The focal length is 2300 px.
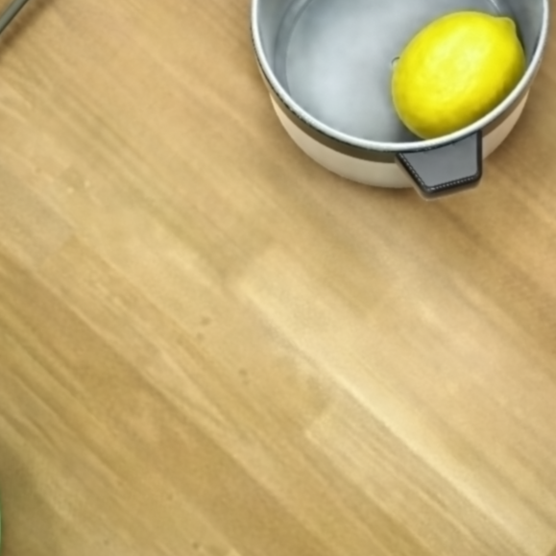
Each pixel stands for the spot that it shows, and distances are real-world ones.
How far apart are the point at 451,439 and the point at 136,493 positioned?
5.29 inches

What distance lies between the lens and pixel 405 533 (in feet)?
3.132

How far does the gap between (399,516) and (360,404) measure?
0.051 metres

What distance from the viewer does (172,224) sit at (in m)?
1.001

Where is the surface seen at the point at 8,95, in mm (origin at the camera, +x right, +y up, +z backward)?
(-120, 81, -1023)

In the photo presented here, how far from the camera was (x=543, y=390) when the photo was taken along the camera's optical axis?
0.971m

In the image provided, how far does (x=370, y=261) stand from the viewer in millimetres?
992

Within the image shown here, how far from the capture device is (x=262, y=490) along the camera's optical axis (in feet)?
3.160

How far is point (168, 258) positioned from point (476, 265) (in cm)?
13.3

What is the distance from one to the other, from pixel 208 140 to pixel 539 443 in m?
0.197

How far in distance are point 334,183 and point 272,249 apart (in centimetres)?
4.0

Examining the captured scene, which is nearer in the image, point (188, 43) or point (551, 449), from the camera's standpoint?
point (551, 449)

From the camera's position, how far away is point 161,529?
96.0 centimetres

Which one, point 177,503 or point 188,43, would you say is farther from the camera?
point 188,43

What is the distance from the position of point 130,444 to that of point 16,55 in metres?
0.187

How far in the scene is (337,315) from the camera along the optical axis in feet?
3.232

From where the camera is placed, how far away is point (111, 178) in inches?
39.71

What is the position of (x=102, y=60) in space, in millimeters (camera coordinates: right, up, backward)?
(-78, 97, -1026)

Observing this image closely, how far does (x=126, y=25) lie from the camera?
1031 millimetres

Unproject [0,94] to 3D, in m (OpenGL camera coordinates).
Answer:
(-0.123, 0.082, -1.023)
